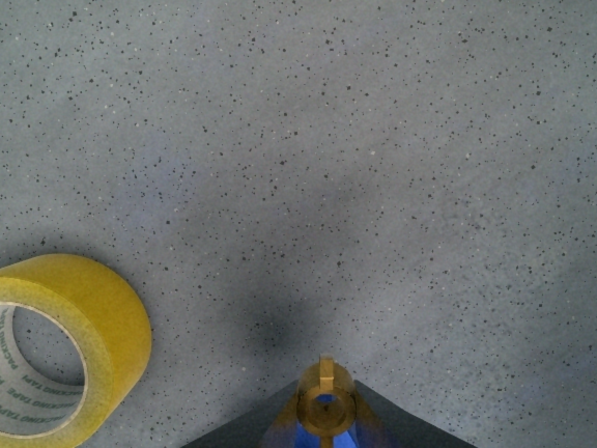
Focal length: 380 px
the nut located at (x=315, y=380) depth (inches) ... 5
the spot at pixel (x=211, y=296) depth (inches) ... 10
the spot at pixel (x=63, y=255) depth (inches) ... 10
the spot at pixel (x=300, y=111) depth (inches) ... 9
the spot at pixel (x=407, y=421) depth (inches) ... 4
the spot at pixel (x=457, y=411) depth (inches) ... 10
